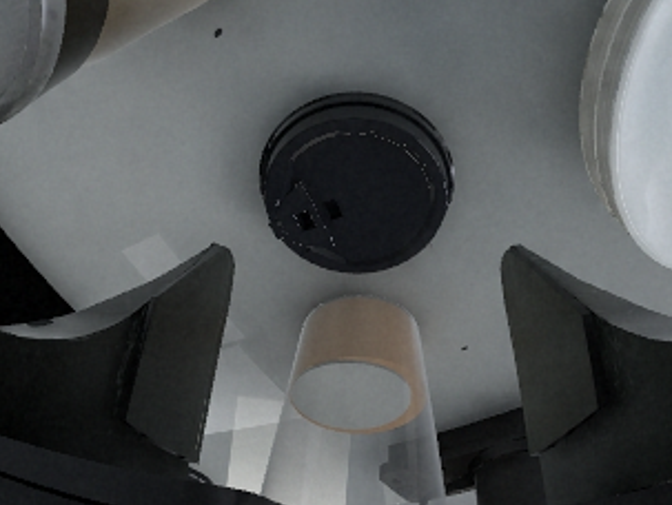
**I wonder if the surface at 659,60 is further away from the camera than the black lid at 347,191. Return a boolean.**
false

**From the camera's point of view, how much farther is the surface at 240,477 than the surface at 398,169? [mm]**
227 mm

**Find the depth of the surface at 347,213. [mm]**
215 mm

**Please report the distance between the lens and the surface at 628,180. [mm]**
153 mm

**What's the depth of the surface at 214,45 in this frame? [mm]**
185 mm

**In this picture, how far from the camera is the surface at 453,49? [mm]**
180 mm

